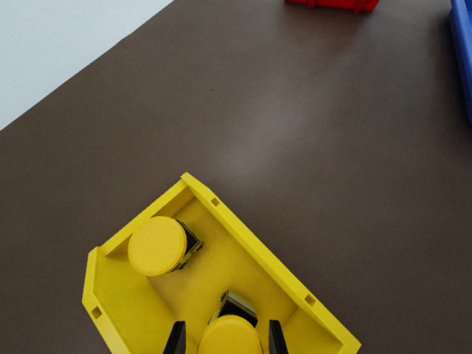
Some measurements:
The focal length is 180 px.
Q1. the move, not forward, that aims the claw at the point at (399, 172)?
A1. Aligning the claw with the point at (399, 172) in the gripper's own frame takes 8.4 inches right and 3.7 inches up.

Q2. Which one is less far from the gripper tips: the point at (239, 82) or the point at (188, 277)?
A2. Comparing the point at (239, 82) with the point at (188, 277), the fingertips are nearer to the point at (188, 277).

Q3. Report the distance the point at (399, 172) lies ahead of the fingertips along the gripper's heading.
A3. Along the tool axis, the point at (399, 172) sits beyond the tool tip by 4.9 inches.

